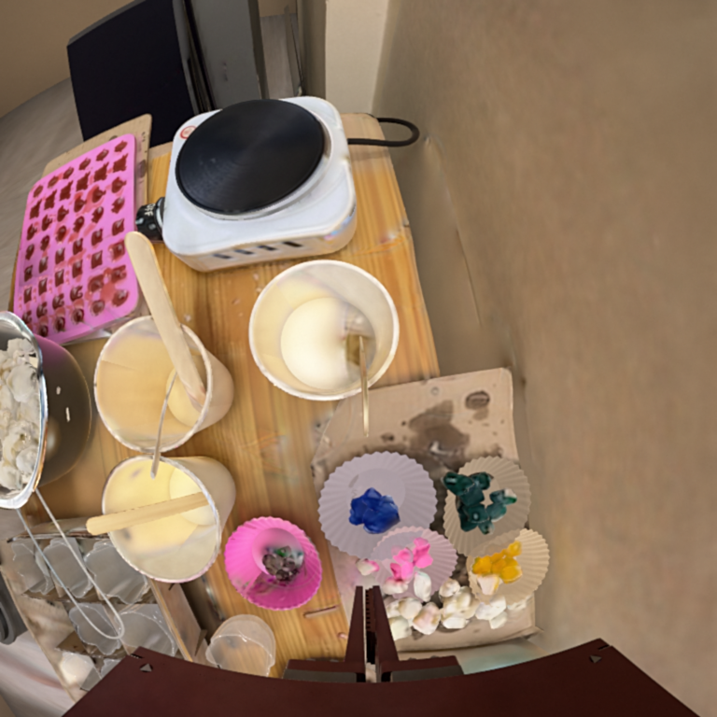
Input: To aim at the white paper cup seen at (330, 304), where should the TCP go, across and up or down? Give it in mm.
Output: 24 millimetres to the left, then 181 millimetres up
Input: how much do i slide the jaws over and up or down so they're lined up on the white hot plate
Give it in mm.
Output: 97 millimetres to the left, then 279 millimetres up
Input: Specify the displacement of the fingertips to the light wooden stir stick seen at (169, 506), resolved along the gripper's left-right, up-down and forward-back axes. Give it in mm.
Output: 133 millimetres to the left, then 37 millimetres up, then 37 millimetres forward
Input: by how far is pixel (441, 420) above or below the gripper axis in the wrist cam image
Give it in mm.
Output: 98 millimetres up
